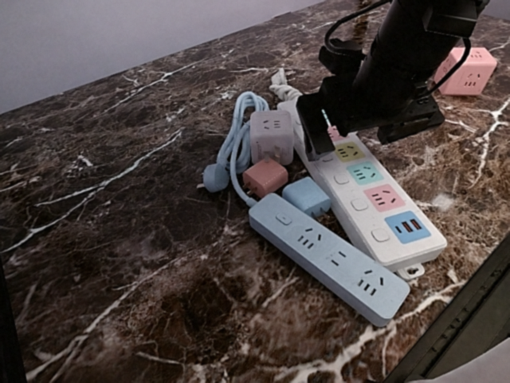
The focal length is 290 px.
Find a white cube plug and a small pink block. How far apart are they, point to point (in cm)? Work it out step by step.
White cube plug: pixel (270, 132), depth ≈ 37.9 cm
Small pink block: pixel (265, 175), depth ≈ 37.1 cm
Offset in the image plane ≈ 5.5 cm
Depth offset = 37.9 - 37.1 = 0.8 cm
Straight-line distance = sqrt(offset in the image plane^2 + depth offset^2) = sqrt(5.5^2 + 0.8^2) = 5.6 cm
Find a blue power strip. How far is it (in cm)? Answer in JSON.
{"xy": [333, 256], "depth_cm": 29.0}
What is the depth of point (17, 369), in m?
0.312
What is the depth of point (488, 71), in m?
0.474
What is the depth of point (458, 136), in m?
0.442
